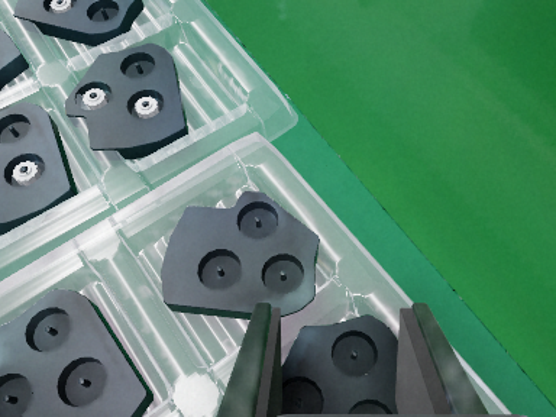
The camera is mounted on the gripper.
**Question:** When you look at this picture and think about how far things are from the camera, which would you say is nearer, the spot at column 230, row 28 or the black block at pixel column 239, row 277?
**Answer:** black block at pixel column 239, row 277

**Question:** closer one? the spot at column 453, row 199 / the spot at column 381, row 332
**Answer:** spot at column 381, row 332

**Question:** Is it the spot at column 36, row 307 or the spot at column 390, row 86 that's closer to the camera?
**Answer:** spot at column 36, row 307

